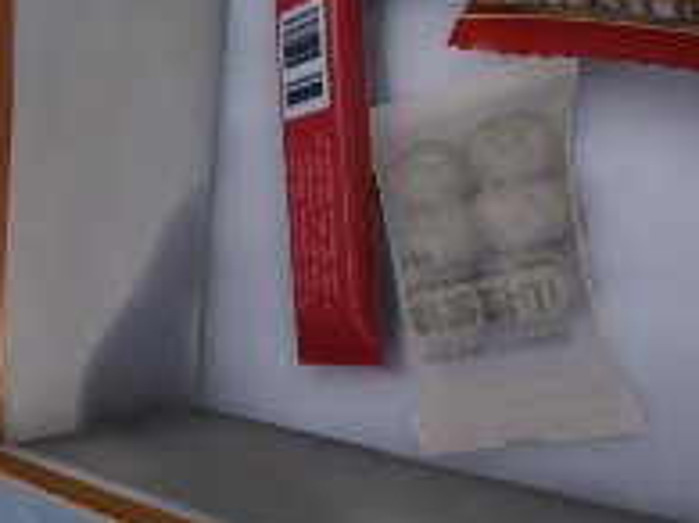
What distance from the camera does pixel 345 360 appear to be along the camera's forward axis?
250 mm

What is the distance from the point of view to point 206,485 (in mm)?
192

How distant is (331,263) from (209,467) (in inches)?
2.82

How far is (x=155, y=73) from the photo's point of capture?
25.2cm

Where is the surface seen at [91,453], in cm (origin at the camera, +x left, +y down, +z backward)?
(7.2, 5.3, -20.5)

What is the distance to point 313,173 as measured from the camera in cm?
24.7

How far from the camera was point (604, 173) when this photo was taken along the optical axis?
0.232m

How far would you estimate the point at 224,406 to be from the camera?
280mm

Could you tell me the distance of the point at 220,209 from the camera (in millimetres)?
283

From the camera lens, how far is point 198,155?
27.5 cm

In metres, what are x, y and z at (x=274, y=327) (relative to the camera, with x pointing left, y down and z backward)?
(0.029, 0.023, -0.272)
